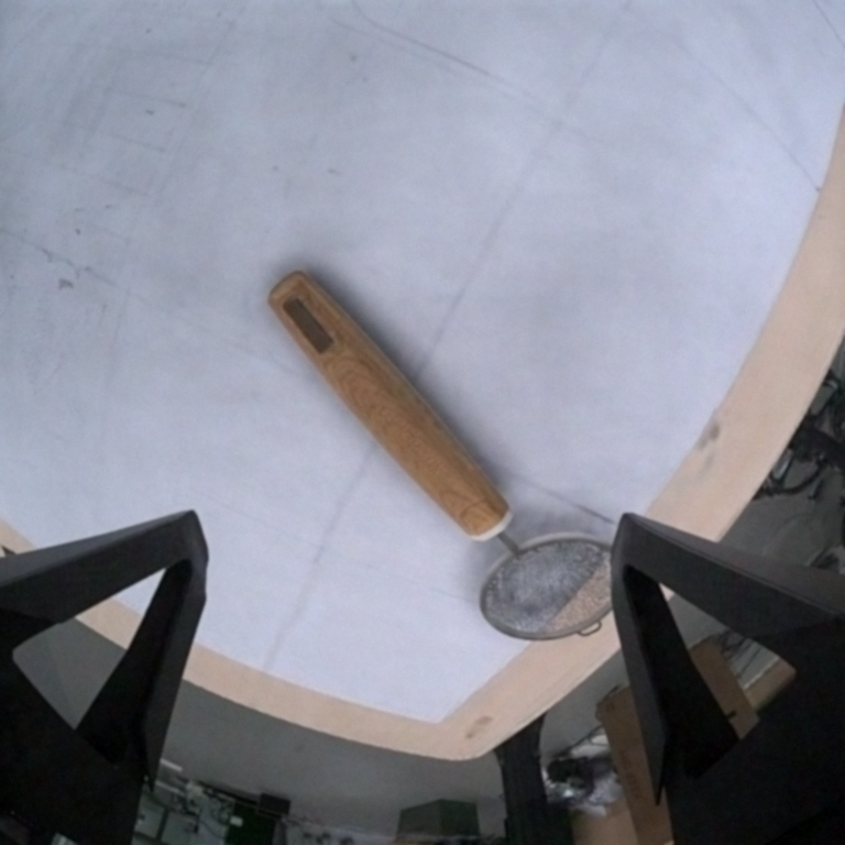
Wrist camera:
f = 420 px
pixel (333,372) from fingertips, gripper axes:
left by 2 centimetres, up by 2 centimetres, forward by 6 centimetres
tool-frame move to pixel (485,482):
right by 3 centimetres, down by 2 centimetres, forward by 6 centimetres
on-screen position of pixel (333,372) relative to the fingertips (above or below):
above
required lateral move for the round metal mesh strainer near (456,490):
right
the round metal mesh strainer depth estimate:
15 centimetres
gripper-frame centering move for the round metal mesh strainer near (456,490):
right by 2 centimetres, down by 2 centimetres
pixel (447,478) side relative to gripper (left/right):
right
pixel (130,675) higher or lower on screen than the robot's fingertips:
lower
